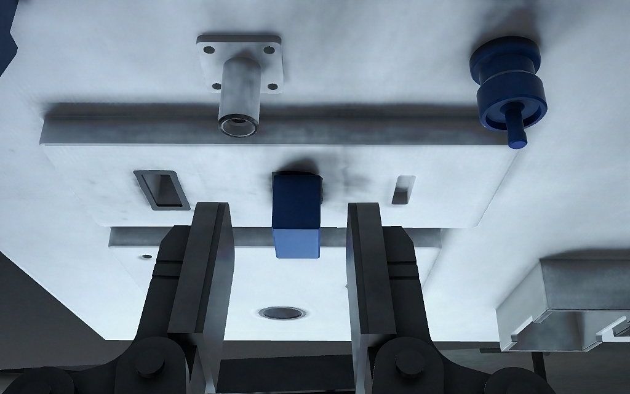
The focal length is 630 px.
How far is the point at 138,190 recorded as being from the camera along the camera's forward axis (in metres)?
0.172

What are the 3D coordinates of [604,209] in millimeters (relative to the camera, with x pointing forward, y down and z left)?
(201, 4, -92)

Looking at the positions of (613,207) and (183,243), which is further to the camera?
(613,207)

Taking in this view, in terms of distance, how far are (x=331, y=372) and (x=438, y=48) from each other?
45.0 cm

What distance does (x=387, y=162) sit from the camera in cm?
15.8

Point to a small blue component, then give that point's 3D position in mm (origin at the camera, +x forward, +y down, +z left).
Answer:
[520, 99], at (123, -19, -40)

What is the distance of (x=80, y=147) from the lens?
0.500 feet

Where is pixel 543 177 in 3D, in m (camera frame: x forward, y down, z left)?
(0.182, -0.006, -0.066)

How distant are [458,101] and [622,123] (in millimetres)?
44

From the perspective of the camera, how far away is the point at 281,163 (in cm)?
15.9

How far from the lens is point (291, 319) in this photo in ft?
0.941

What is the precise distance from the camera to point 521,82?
0.123m

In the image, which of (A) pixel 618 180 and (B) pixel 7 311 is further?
(B) pixel 7 311

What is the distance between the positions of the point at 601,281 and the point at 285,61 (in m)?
0.162

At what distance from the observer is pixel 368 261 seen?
0.129 m

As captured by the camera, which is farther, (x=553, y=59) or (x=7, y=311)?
(x=7, y=311)

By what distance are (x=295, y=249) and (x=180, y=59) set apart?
0.195 ft

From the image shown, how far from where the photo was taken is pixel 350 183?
16.8cm
